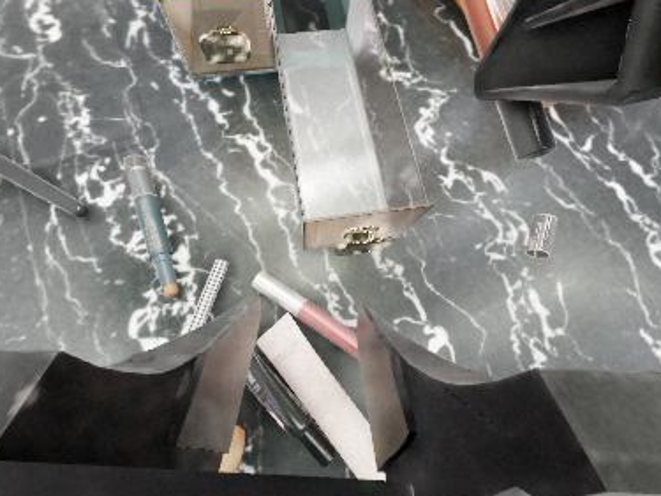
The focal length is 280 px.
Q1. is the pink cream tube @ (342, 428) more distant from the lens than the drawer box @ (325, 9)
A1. Nope

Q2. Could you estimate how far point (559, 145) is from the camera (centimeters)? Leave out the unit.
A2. 27.8

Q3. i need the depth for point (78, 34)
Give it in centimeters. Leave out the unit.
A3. 26.1

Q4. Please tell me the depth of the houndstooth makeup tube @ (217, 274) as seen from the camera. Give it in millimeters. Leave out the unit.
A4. 208

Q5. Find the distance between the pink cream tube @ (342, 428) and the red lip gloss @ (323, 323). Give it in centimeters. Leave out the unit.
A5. 6.4

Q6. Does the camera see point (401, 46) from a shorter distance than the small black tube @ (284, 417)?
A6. Nope

